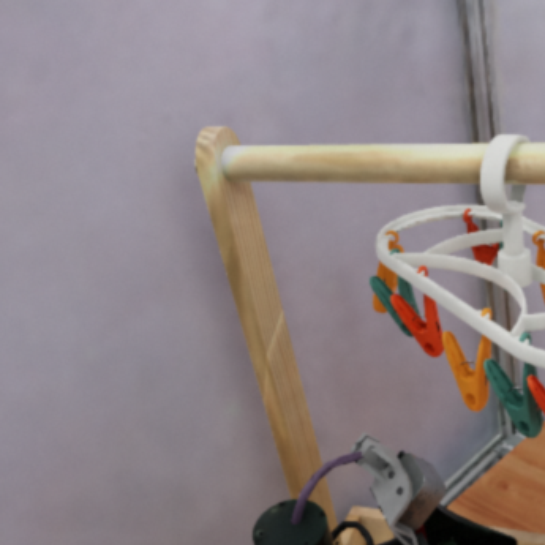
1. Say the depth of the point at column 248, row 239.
about 744mm
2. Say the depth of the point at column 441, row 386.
about 1136mm
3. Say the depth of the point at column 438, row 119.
about 1004mm
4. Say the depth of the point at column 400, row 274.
about 679mm
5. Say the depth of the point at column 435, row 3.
about 955mm
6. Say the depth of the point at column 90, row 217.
about 755mm
